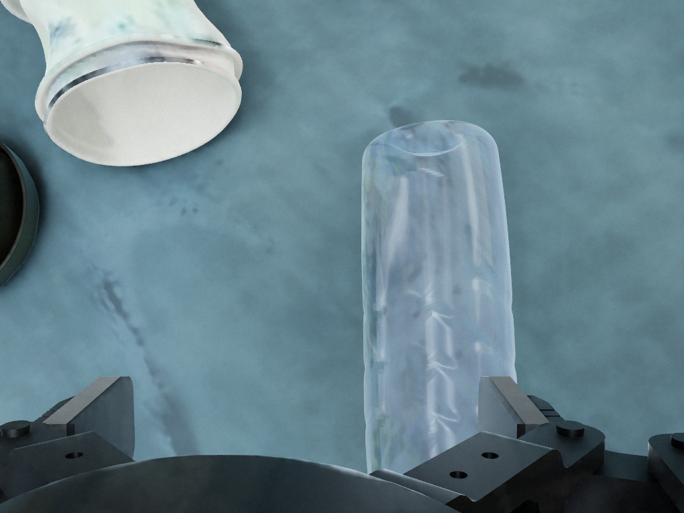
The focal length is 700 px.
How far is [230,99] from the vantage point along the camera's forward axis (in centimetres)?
29.2

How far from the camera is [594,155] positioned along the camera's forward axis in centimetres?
30.4

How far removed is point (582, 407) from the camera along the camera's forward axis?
28.7 cm

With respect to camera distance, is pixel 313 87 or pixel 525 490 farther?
pixel 313 87

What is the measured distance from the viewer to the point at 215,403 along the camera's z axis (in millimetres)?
294

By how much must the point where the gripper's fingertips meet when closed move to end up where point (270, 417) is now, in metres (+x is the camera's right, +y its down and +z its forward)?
(-0.021, 0.029, 0.115)

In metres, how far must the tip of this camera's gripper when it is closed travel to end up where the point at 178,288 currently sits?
0.143

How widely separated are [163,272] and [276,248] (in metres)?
0.051

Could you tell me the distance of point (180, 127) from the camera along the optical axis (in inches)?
12.28

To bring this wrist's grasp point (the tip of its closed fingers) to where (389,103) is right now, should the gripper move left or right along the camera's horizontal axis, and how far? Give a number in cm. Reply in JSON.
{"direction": "right", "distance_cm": 3.0}

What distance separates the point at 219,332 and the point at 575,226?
160 millimetres

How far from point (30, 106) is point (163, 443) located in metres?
0.166

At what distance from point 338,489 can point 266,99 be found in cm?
28.5

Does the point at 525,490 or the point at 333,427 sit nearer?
the point at 525,490

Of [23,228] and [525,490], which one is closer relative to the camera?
[525,490]

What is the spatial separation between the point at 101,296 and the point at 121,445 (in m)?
0.154

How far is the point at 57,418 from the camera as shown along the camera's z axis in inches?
5.39

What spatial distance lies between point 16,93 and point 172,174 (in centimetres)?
8.5

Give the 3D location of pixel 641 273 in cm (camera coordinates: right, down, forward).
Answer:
(12.7, 0.7, 29.5)

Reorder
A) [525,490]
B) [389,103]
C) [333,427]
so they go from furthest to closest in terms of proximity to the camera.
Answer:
[389,103]
[333,427]
[525,490]

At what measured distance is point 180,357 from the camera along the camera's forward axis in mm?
298

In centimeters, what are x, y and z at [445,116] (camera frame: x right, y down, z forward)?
(4.6, -6.2, 31.1)

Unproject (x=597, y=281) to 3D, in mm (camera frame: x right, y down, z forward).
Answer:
(108, 11, 295)

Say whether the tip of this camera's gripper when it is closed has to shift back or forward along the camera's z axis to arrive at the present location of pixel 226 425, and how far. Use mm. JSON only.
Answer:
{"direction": "forward", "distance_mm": 115}

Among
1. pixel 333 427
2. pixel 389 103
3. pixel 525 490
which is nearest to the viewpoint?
pixel 525 490

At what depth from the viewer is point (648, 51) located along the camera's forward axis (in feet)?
1.020

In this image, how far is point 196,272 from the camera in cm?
30.4
